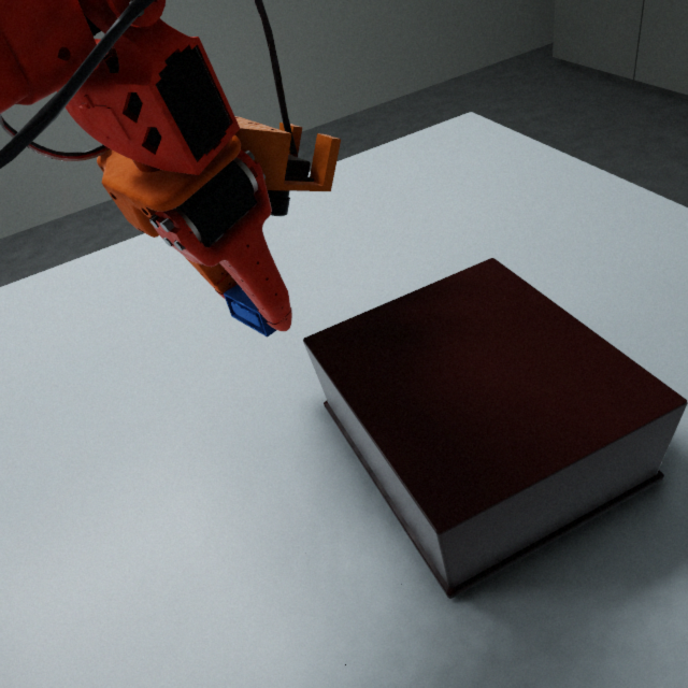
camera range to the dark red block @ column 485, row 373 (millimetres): 281
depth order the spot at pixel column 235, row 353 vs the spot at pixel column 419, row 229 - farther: spot at pixel column 419, row 229
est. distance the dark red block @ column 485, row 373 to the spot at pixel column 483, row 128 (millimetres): 394
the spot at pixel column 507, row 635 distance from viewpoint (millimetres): 244
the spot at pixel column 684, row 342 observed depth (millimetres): 346
